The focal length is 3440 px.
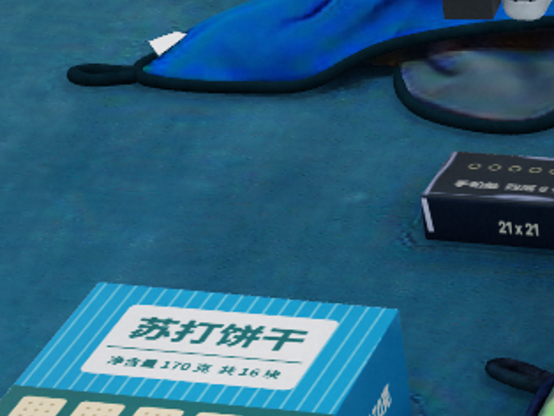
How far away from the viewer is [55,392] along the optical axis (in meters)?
1.571

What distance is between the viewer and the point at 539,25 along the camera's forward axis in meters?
1.933

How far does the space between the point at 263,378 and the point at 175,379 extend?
0.041 metres

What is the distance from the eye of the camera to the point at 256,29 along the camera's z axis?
1977 mm

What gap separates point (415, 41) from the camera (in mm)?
1937

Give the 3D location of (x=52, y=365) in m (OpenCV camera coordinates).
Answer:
(-0.104, 0.073, 1.593)

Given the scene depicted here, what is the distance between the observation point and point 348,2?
6.497 ft

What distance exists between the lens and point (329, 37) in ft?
6.440

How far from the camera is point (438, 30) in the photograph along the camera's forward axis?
193.7 cm

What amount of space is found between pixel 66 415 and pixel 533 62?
18.82 inches

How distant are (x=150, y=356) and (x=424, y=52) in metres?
0.422

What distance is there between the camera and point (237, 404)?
154.1cm

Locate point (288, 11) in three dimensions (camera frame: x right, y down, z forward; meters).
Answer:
(0.007, -0.114, 1.995)
